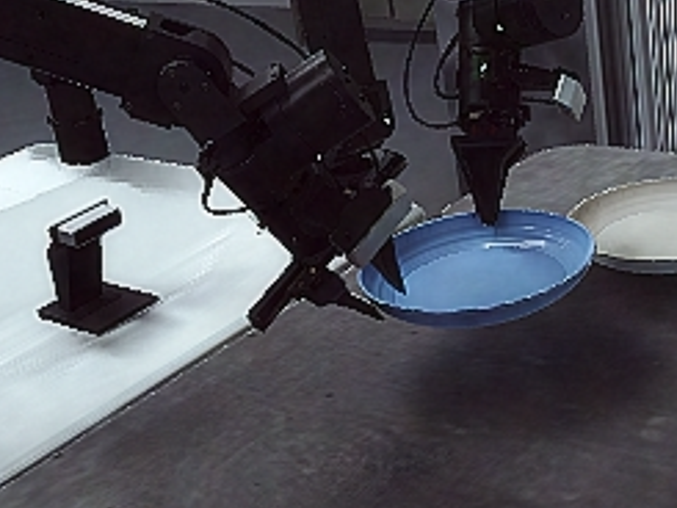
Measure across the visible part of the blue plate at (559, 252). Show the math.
True size: about 19.7 cm
Edge pixels: (357, 277), (590, 262)
Size in the image = sqrt((590 - 357)^2 + (277 - 262)^2) = 233 px
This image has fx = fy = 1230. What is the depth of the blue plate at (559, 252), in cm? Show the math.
Distance = focal length * true size / size in the image = 1230 * 19.7 / 233 = 104.0 cm
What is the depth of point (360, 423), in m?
0.977
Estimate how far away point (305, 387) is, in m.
1.043
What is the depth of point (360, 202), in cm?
85.1
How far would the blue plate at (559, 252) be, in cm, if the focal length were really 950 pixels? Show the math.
Distance = focal length * true size / size in the image = 950 * 19.7 / 233 = 80.3 cm
